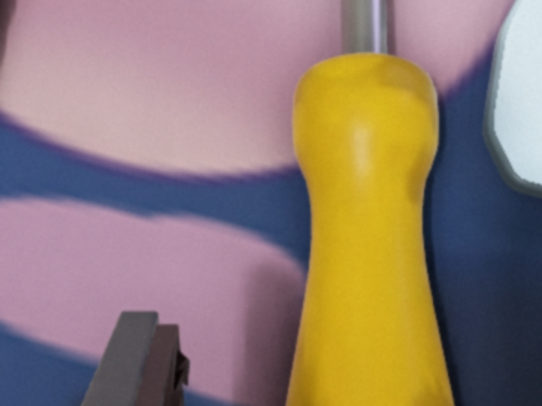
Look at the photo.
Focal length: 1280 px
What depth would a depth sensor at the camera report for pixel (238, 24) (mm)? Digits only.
187

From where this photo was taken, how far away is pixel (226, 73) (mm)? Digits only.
185

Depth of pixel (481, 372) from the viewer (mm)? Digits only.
176

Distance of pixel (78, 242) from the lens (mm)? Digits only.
177

